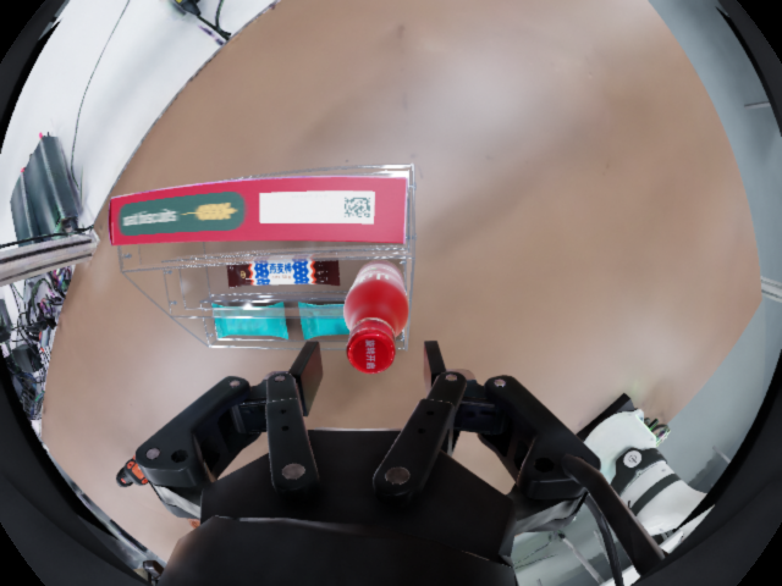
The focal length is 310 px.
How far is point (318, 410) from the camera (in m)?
0.485
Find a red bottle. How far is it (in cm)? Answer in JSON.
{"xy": [383, 282], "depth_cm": 23.4}
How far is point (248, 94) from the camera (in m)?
0.358
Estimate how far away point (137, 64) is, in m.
0.328
